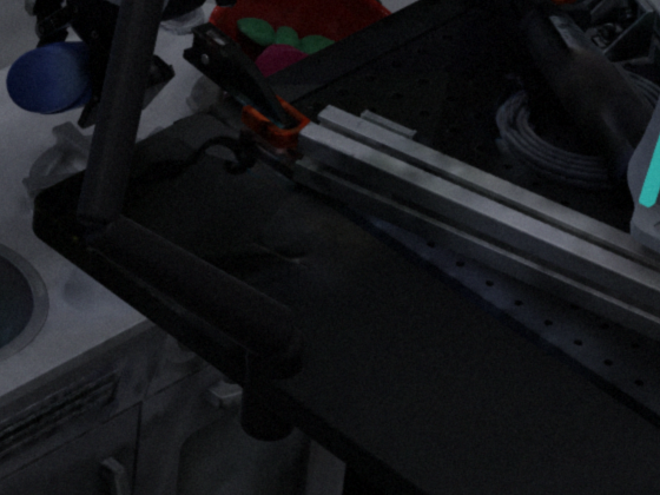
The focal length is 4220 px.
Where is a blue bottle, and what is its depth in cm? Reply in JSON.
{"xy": [65, 66], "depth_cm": 312.6}
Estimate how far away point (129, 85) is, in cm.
253.1
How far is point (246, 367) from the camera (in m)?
2.609
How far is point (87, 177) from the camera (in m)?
2.522
